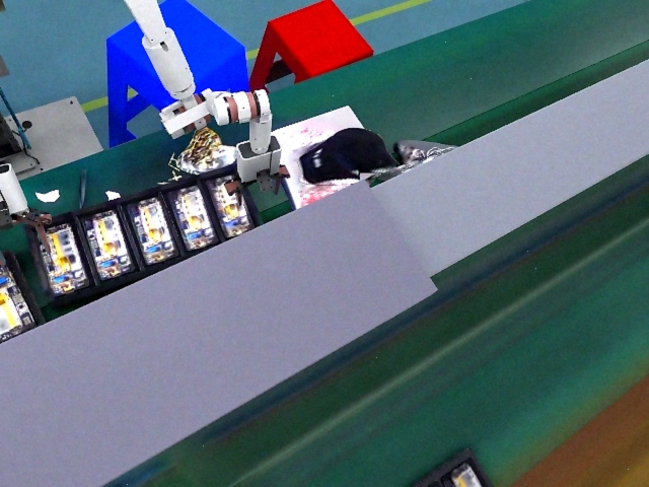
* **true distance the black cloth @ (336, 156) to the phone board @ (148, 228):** 50.8 cm.
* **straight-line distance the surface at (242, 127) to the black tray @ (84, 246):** 50.9 cm.
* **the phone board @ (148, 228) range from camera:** 121.8 cm.
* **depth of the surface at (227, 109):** 90.7 cm.
